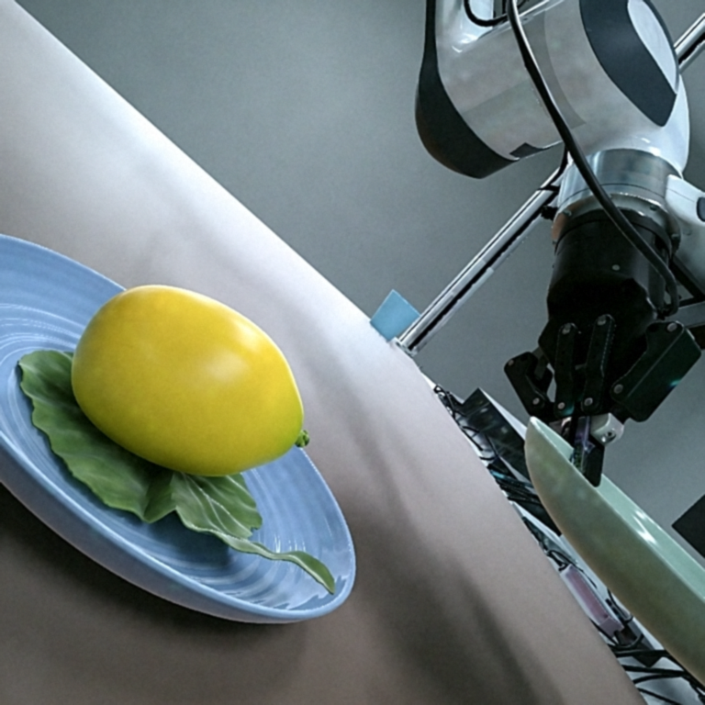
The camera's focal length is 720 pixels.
depth to the green plate seen at (587, 514) (centimetres):
28.3
the yellow lemon seen at (148, 358) distance to camera (centimetres):
24.5
3D dist the yellow lemon seen at (148, 358) to the green plate seen at (587, 514) (centimetres):
17.7
true distance the surface at (490, 79) to the surface at (461, 102) (centimetres):
2.8
the surface at (461, 102) z-depth (centimetres):
53.1
the surface at (477, 599) / the surface at (50, 519) distance (centimetres):
36.6
